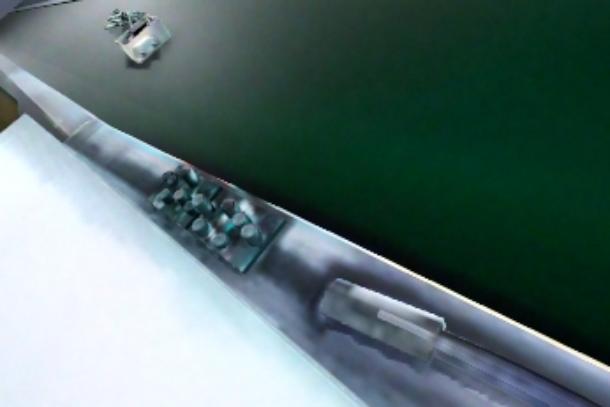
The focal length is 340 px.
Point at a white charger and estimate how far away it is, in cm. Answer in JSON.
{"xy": [147, 43], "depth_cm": 42.6}
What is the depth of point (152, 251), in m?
0.11
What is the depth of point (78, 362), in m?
0.10
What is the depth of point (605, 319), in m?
0.10
